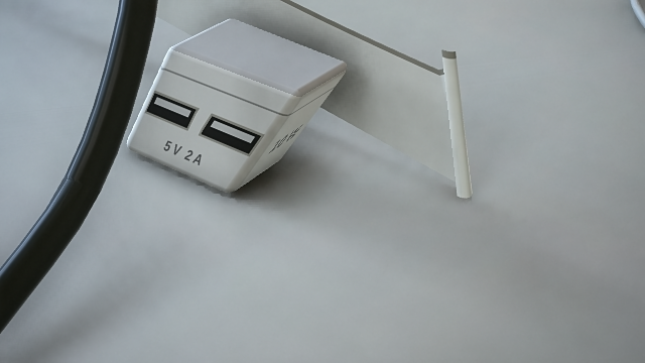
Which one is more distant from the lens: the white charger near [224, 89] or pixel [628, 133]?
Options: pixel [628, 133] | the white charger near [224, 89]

pixel [628, 133]

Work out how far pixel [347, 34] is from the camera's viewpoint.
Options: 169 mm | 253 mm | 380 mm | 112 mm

169 mm

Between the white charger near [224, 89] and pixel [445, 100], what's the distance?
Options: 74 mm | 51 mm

51 mm

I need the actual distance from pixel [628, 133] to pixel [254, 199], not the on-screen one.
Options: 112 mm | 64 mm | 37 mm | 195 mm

112 mm

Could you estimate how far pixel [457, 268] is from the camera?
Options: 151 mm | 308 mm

151 mm

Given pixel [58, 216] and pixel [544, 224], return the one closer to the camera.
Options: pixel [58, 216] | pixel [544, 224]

pixel [58, 216]

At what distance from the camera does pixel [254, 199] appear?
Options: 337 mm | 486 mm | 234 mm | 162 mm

162 mm

